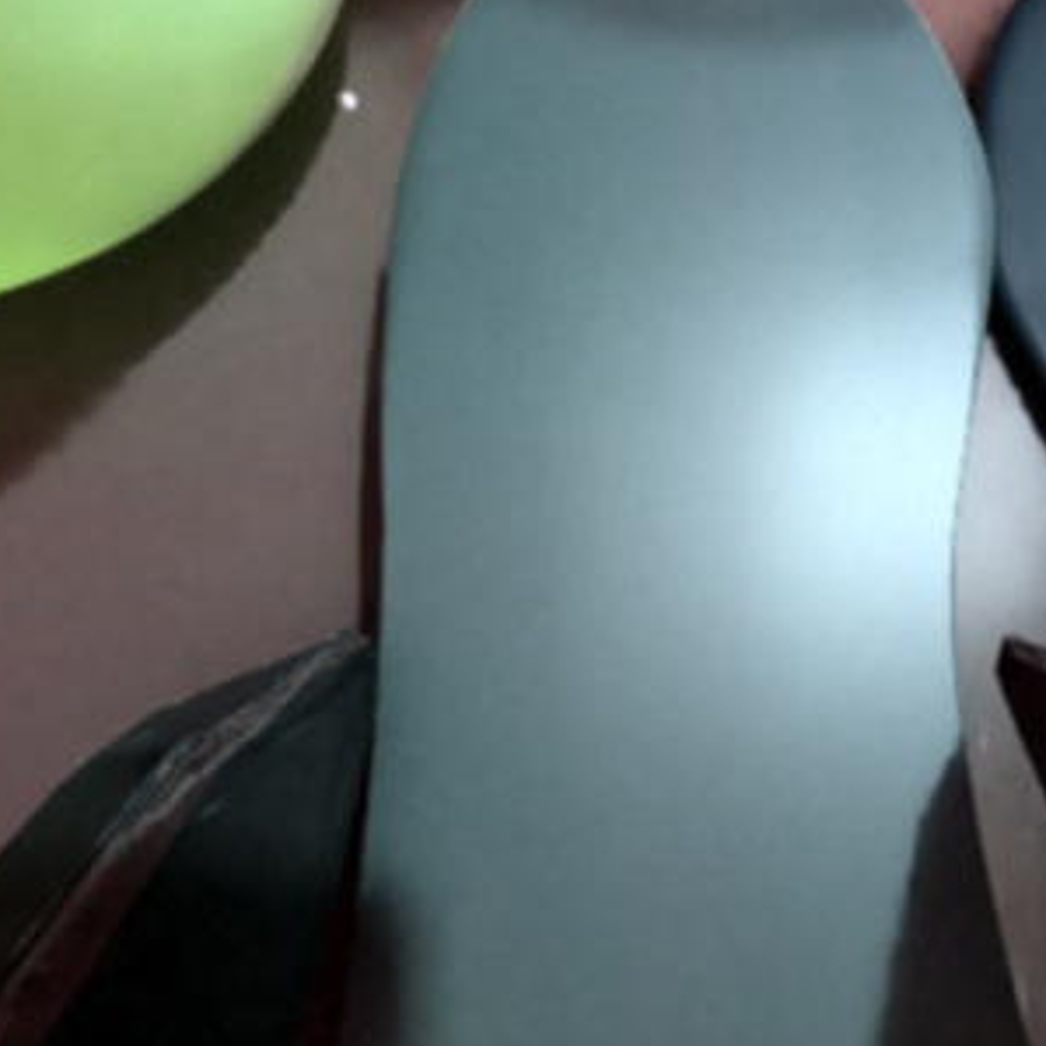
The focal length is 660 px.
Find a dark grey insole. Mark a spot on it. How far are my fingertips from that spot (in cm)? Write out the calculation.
Where the fingertips would meet: pixel (681, 653), depth ≈ 7.9 cm
Dark grey insole: pixel (788, 411), depth ≈ 8.6 cm
Ahead = object depth − fingertip depth = 8.6 − 7.9 = 0.7 cm
Right of the fingertips ≈ 1.5 cm
Down from the fingertips ≈ -2.9 cm
Distance = √(ahead² + right² + down²) = √(0.7² + 1.5² + (-2.9)²) = 3.3 cm
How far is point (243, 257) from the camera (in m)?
0.12
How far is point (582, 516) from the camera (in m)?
0.08
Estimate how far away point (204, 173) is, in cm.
10.3
